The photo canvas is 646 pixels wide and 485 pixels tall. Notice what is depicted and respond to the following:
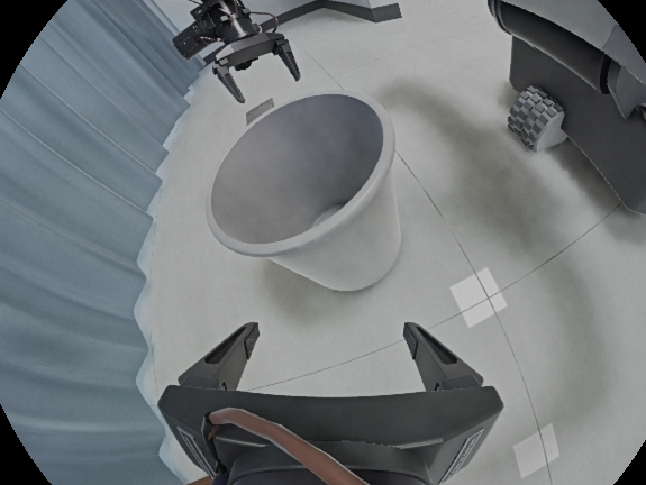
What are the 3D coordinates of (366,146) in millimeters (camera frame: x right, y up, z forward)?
(60, 134, 331)

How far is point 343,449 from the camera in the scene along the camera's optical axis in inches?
1.66

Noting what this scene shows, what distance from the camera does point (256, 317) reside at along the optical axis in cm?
47.0

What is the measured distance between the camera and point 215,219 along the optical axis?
0.262m

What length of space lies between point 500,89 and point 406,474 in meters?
0.776

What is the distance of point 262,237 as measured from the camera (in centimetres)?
35.7

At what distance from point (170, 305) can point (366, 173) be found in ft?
1.973

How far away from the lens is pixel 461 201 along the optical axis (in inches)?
15.86

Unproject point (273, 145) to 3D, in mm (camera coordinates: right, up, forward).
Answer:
(-74, 145, 353)

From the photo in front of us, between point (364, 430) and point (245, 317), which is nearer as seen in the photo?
point (364, 430)

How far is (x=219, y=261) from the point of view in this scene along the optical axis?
573 millimetres

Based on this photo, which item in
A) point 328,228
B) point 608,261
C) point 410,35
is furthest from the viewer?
point 410,35

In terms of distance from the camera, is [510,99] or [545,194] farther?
[510,99]

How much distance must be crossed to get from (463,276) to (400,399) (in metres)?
0.352

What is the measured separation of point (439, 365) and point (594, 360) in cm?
41.6

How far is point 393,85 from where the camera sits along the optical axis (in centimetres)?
60.3

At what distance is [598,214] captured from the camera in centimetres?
27.0

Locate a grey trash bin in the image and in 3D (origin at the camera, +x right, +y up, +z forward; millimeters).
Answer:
[275, 172], at (-75, 111, 384)
